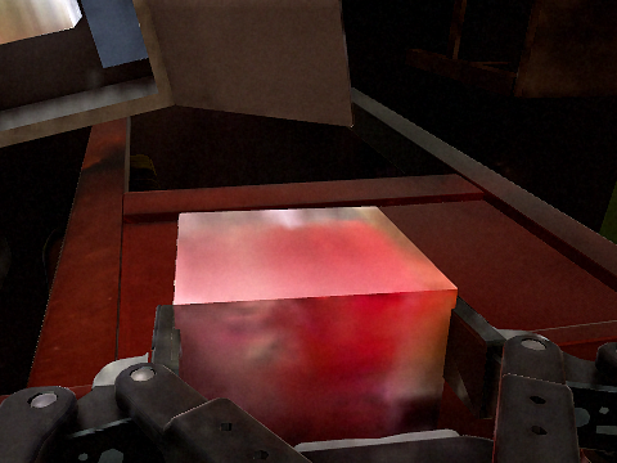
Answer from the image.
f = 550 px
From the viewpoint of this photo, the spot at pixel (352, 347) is 149 mm away.
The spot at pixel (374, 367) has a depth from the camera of 152 mm.
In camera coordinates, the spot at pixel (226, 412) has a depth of 92 mm.
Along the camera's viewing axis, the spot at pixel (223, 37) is 408 mm out.
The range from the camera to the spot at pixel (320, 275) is 152 mm.
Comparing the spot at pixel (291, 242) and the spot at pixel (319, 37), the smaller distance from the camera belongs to the spot at pixel (291, 242).
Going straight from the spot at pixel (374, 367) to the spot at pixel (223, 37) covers 324 mm.
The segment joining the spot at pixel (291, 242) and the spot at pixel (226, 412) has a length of 87 mm.
